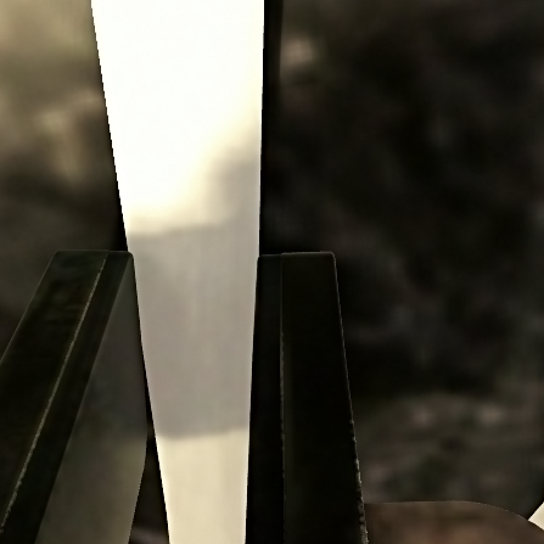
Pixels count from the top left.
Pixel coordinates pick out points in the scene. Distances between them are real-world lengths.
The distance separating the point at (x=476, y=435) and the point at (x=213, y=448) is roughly 0.028 metres.
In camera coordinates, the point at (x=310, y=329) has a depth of 0.062 metres.
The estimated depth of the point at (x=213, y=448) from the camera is 0.084 metres.
